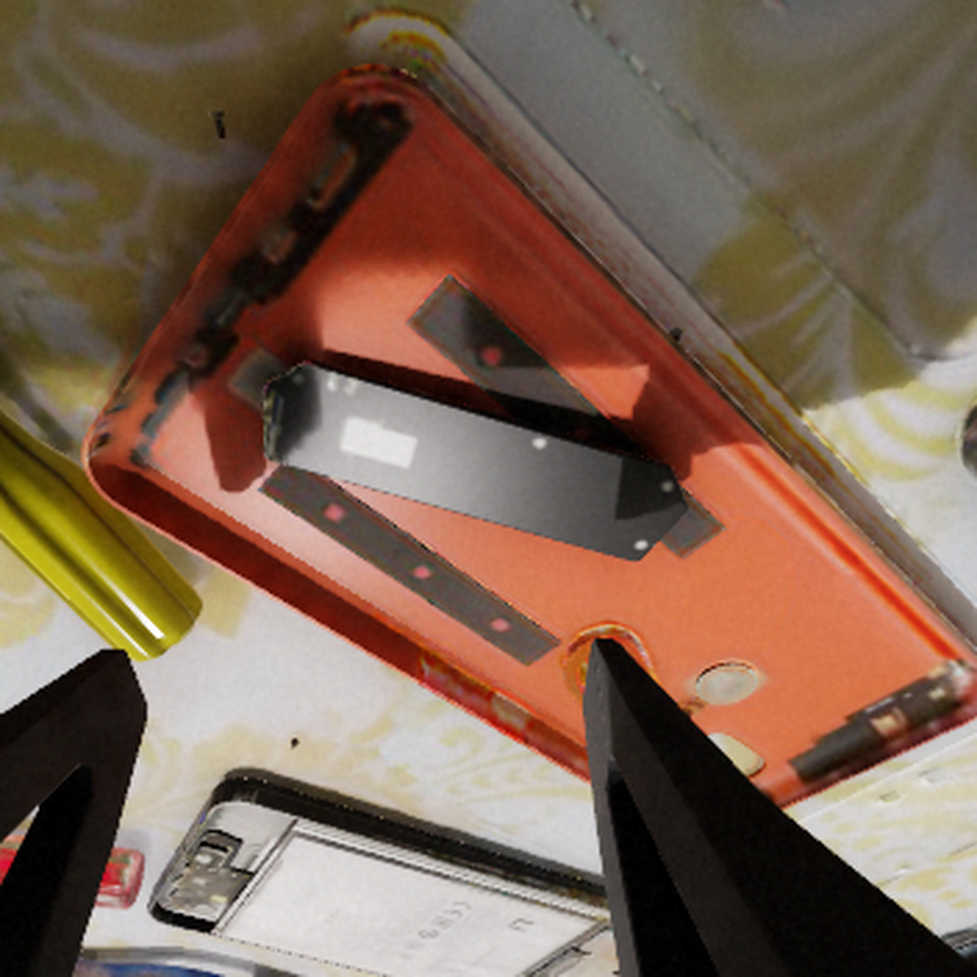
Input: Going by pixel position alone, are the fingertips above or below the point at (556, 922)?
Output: Above
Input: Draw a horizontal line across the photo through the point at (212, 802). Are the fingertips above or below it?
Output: Above
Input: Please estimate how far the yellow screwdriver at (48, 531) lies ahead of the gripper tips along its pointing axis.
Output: 1.8 cm
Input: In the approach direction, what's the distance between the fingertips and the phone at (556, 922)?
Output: 2.5 cm
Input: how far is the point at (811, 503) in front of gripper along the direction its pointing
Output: 2.9 cm
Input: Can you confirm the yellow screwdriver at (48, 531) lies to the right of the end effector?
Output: No
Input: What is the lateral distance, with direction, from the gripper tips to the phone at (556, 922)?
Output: 4.3 cm right
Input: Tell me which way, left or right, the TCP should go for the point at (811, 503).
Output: Right
